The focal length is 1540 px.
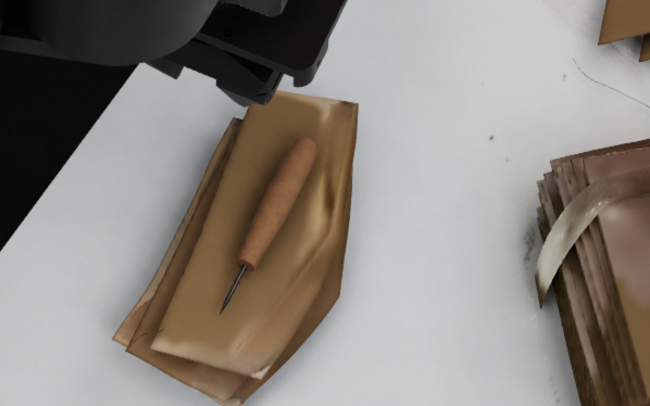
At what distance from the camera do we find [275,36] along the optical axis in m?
0.517

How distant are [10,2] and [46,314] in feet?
0.941

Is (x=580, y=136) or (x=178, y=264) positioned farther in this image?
(x=580, y=136)

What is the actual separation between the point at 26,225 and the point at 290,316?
14.1 cm

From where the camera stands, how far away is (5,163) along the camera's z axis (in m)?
1.467

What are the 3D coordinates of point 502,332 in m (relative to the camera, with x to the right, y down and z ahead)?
(0.083, 0.061, 0.723)

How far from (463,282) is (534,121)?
10.4 centimetres

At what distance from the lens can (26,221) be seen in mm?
728

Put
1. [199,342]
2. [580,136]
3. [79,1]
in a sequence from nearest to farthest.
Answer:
[79,1] < [199,342] < [580,136]

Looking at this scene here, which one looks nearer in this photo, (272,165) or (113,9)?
(113,9)

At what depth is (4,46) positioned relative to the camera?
17.26 inches

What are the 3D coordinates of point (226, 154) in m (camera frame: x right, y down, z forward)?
(-0.047, -0.023, 0.731)

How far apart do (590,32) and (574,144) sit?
74 mm

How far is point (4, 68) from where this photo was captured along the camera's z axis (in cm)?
152.2

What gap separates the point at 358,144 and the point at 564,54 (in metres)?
0.127

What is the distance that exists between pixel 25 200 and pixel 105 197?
73.2 centimetres

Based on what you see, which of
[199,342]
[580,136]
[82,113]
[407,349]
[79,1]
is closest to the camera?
[79,1]

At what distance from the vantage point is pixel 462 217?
753 millimetres

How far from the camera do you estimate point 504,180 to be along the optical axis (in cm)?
76.6

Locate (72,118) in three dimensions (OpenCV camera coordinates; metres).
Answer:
(-0.246, -0.082, 1.500)

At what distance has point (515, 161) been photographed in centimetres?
77.3

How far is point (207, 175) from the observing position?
0.732 m

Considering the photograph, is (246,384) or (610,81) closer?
(246,384)
